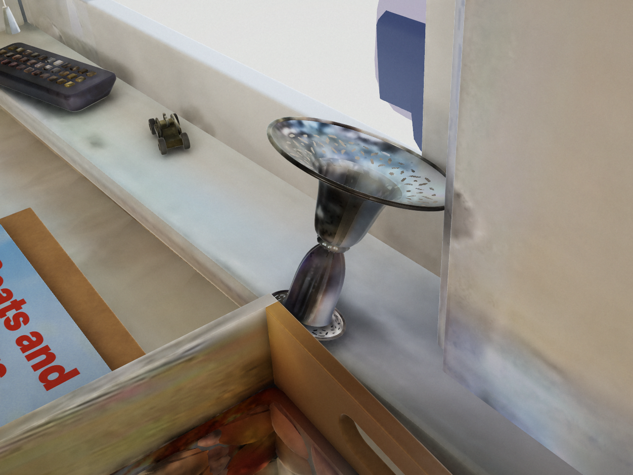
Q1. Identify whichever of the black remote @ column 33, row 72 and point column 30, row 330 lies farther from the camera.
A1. I'd go with the black remote @ column 33, row 72.

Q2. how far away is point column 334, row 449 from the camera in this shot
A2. It's 31.0 centimeters away.

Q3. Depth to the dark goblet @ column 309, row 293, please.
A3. Estimated at 36.1 centimeters.

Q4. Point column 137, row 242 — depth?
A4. Approximately 57.3 centimeters.

